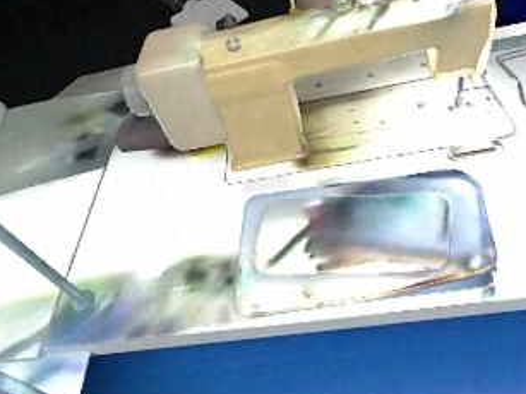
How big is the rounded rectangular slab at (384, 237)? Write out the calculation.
True span: about 33.3 cm
Edge pixels: (238, 262), (489, 220)
Span in pixels = sqrt((489 - 238)^2 + (262 - 220)^2) = 254 px
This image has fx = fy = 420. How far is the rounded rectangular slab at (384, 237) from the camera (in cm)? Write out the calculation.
Depth = focal length * true span / span in pixels = 420 * 33.3 / 254 = 55.1 cm
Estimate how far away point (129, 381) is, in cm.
69.8
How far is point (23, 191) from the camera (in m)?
0.836
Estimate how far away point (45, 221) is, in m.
0.759
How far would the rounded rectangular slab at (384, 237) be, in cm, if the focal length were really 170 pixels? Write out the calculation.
Depth = focal length * true span / span in pixels = 170 * 33.3 / 254 = 22.3 cm
